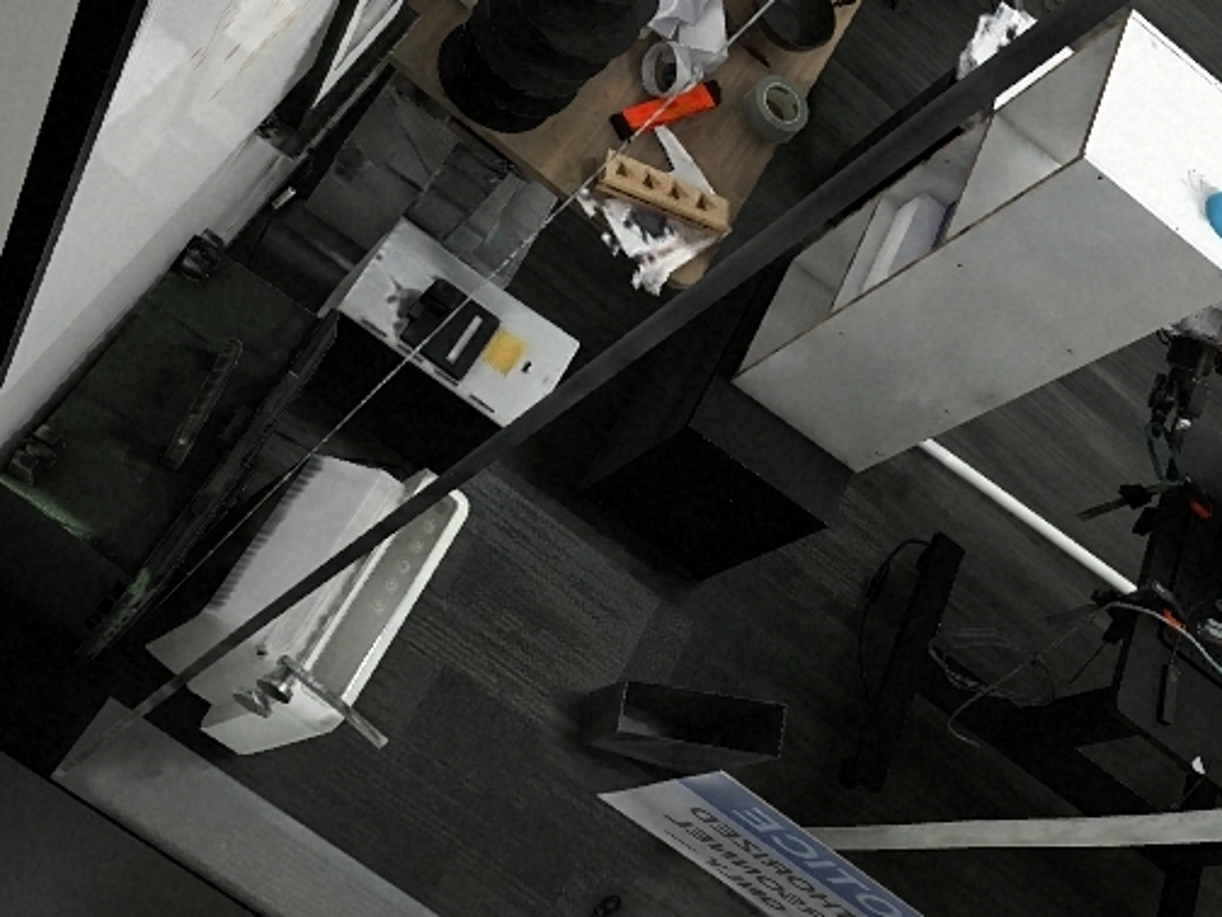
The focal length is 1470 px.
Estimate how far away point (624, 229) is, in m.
2.328
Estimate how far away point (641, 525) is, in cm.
290.6
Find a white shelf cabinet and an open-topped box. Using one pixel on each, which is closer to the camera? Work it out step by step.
White shelf cabinet: pixel (1138, 251), depth ≈ 198.8 cm
Open-topped box: pixel (701, 741), depth ≈ 283.8 cm
Compare the depths: 198.8 < 283.8
Answer: white shelf cabinet
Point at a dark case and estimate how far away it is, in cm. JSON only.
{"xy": [170, 464], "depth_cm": 197.5}
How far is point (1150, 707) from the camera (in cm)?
226.9
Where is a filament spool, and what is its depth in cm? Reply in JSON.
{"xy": [551, 66], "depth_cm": 212.3}
